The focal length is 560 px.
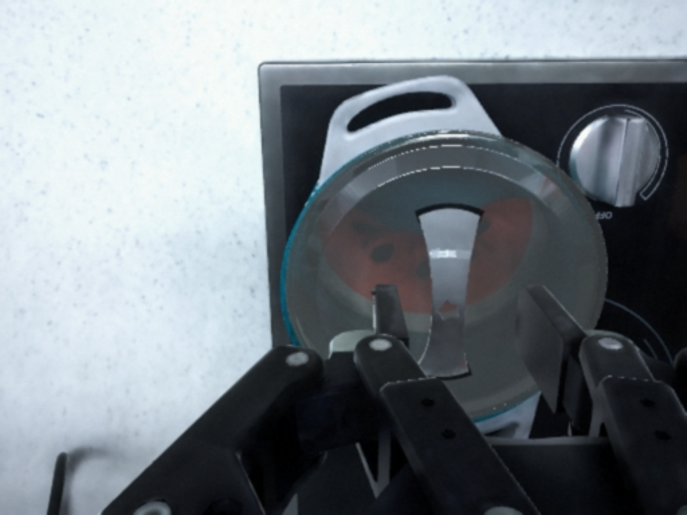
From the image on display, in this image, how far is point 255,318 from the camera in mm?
297

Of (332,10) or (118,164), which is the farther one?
(118,164)

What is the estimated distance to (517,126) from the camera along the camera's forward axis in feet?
0.857

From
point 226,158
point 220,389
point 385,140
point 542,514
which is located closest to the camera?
point 542,514

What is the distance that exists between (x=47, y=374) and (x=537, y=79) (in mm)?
297

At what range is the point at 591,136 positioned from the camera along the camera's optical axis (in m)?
0.257

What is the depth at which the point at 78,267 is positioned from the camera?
28.9cm

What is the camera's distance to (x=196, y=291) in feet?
0.960

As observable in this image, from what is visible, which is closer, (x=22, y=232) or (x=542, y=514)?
(x=542, y=514)

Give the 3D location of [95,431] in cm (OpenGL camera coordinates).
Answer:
(-14.2, -10.0, -31.9)

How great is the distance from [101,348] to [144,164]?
0.106 metres

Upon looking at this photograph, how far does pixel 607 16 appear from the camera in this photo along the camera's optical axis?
25.1 centimetres

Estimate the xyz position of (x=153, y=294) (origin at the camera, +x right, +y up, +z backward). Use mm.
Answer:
(-100, -19, -293)

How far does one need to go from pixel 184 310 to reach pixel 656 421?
24.6cm

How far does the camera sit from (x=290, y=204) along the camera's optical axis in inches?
10.76

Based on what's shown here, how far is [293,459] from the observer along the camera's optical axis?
12.2 centimetres

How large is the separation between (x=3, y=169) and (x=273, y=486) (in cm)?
24.3
